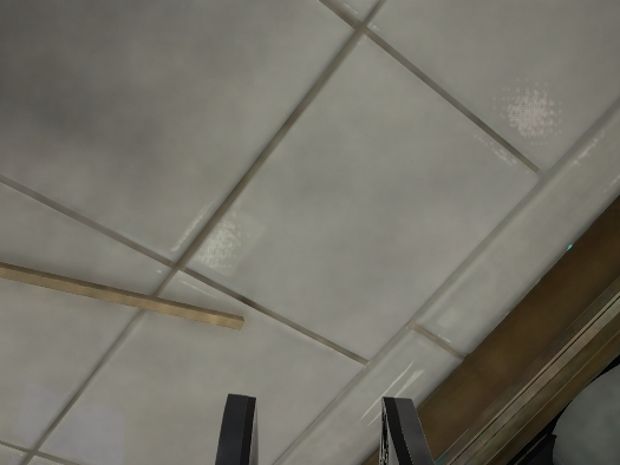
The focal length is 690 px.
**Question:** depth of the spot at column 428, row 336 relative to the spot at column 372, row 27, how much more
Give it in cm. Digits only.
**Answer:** 7.8

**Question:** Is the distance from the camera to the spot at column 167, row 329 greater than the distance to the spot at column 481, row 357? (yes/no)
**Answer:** no

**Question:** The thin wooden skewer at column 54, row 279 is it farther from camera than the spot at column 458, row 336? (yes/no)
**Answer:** no

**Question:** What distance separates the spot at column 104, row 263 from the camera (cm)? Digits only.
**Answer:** 25.4

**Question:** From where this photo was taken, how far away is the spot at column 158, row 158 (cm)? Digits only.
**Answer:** 23.8

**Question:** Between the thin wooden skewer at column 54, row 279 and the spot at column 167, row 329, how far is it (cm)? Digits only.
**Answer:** 5.0

